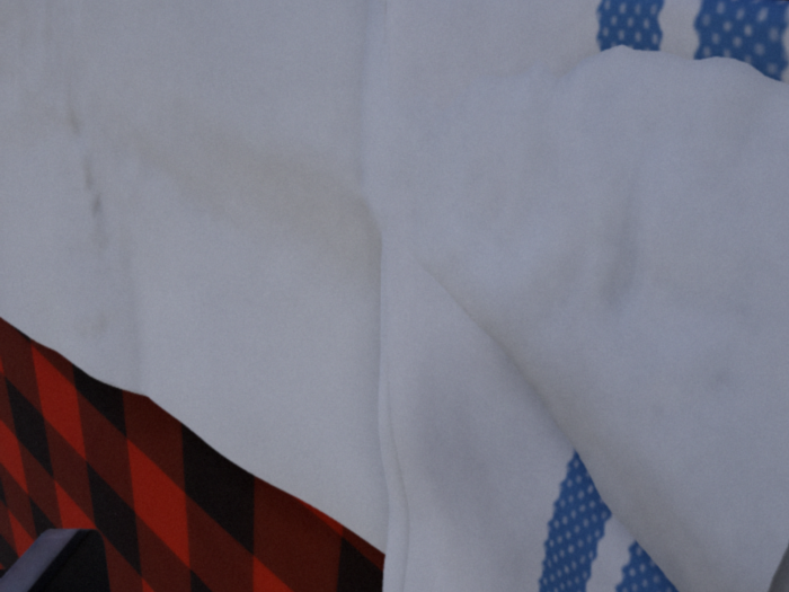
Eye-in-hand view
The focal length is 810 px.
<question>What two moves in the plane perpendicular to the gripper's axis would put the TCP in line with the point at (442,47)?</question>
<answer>You'd move 0.3 cm right and 7.2 cm up.</answer>
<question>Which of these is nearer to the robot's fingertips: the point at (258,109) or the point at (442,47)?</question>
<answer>My pick is the point at (442,47).</answer>
